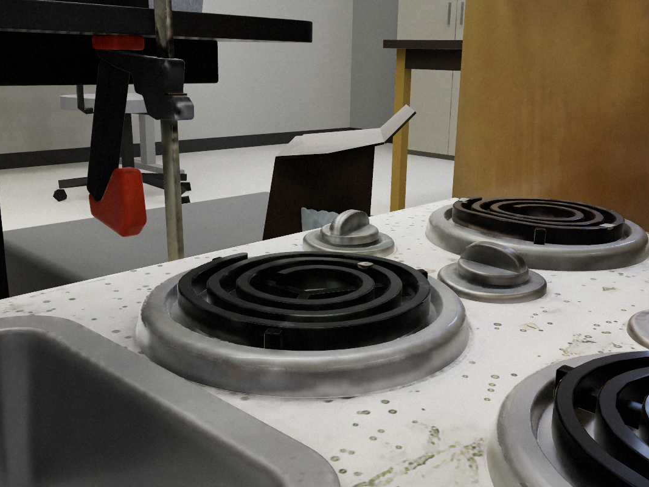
Q: Which sits closer to the camera, point x=188, y=456 or the dark brown open container @ x=346, y=162, in this frame?
A: point x=188, y=456
Q: distance point x=381, y=479 and the dark brown open container @ x=346, y=162
Give it in m.
A: 0.951 m
Q: Can you see whether point x=292, y=36 or point x=381, y=479 is farther from the camera?
A: point x=292, y=36
Q: From point x=636, y=279, how far is point x=550, y=208 in m?
A: 0.099 m
Q: What's the depth to point x=600, y=262 in m?
A: 0.374 m
Q: Is point x=636, y=279 nearer than 0.5 m to the camera or not?
A: yes
